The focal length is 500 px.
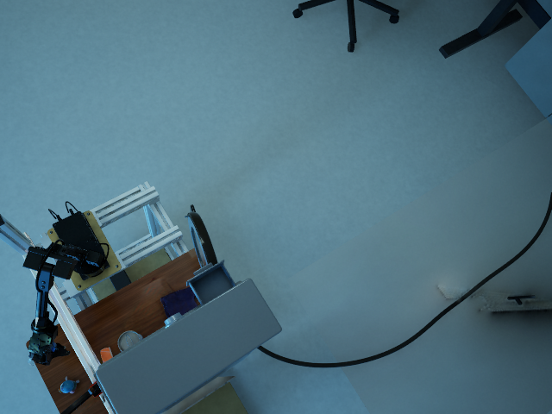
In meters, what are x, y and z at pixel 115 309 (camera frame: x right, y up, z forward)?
(-0.495, -0.315, 1.552)

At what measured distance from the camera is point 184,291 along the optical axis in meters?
1.590

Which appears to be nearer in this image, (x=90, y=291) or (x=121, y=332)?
(x=121, y=332)

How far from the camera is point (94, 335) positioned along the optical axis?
1519 millimetres

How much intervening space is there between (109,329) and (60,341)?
14.2cm

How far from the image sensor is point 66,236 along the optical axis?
148.4cm

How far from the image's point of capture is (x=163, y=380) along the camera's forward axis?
3.478ft

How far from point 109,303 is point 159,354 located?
548 mm

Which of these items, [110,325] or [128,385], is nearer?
[128,385]

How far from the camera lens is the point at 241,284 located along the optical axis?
3.780 feet

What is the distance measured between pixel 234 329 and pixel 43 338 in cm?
48.9

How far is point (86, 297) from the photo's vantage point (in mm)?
1568

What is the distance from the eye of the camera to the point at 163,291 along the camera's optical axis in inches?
62.68

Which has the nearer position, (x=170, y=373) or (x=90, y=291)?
(x=170, y=373)

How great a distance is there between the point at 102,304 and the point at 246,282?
0.624 meters

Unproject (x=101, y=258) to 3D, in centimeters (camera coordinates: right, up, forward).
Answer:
(-49.5, -14.6, 142.9)

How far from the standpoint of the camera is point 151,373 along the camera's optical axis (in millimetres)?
1061
